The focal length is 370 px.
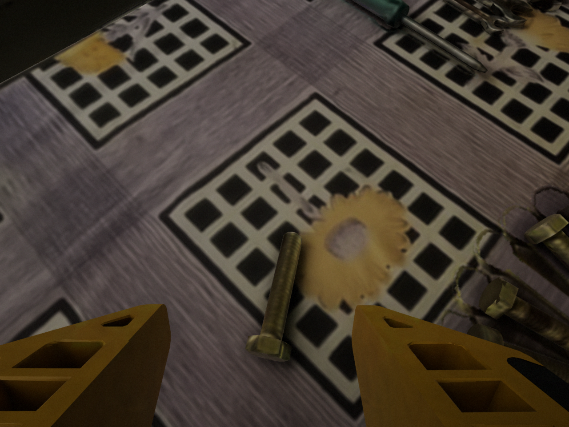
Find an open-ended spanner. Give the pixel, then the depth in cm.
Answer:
(468, 7), 25.0 cm

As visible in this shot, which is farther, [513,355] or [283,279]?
[283,279]

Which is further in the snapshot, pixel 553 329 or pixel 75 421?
pixel 553 329

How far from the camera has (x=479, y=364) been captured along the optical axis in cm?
6.6

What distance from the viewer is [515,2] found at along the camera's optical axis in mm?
251

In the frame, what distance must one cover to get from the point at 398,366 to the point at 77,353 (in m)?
0.06

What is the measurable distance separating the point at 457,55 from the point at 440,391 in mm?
226

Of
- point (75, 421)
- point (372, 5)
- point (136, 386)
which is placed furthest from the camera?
point (372, 5)

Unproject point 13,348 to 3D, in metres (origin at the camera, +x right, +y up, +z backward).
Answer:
(-0.050, -0.025, -0.068)

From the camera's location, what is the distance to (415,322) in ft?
0.27

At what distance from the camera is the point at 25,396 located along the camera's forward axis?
0.06m

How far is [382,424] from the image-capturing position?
75mm

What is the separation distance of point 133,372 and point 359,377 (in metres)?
0.05

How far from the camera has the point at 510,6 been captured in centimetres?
24.9

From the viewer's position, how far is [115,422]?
0.07 meters

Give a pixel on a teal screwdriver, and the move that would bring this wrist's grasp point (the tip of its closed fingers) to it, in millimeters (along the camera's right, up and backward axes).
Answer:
[393, 9], offset (76, 158, -138)

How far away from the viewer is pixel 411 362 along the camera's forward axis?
0.07 meters

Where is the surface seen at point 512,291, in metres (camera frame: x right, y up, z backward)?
(0.098, -0.033, -0.158)
